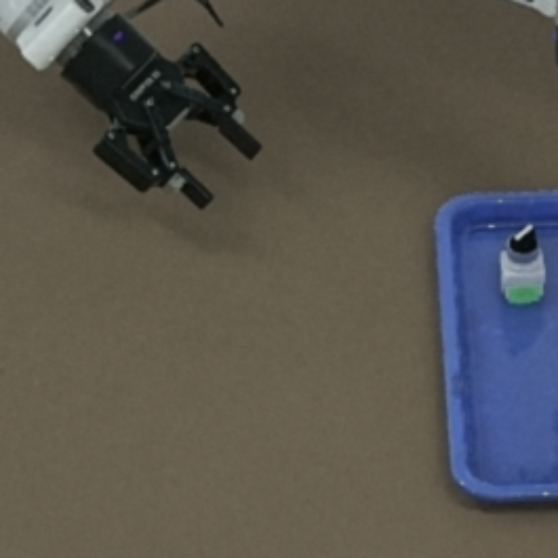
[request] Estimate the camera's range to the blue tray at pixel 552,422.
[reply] 276 cm
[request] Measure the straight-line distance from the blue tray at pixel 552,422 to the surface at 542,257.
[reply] 15 cm
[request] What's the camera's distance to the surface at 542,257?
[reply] 283 cm
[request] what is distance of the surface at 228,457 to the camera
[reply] 275 cm
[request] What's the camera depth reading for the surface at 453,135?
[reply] 300 cm
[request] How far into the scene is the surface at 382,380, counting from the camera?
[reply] 280 cm
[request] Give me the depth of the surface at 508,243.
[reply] 282 cm
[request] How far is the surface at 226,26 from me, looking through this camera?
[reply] 310 cm
